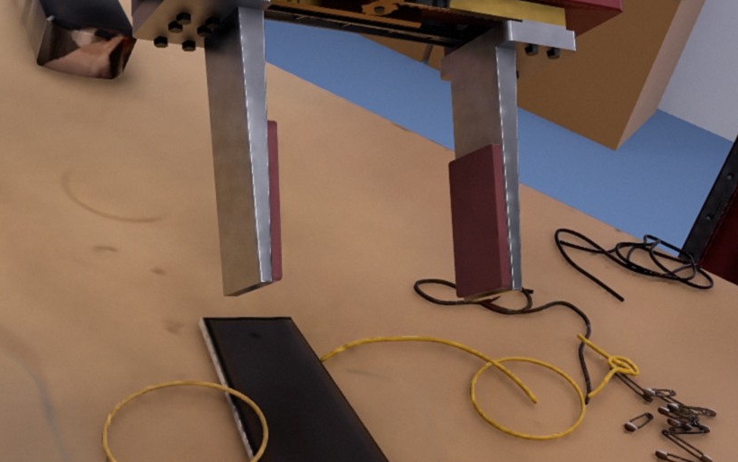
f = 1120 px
- camera-nearest of the yellow rubber band @ (104, 446) and the loose black string @ (643, 270): The yellow rubber band.
- distance camera to point (159, 436): 33 centimeters.
- point (549, 235) compared to point (700, 223), nearer: Point (549, 235).
- point (389, 446) z-depth: 36 centimeters.
- the loose black string @ (643, 270) to the yellow rubber band @ (104, 446) dist: 30 centimeters.
- sensor-to-point (501, 330) distance: 45 centimeters.
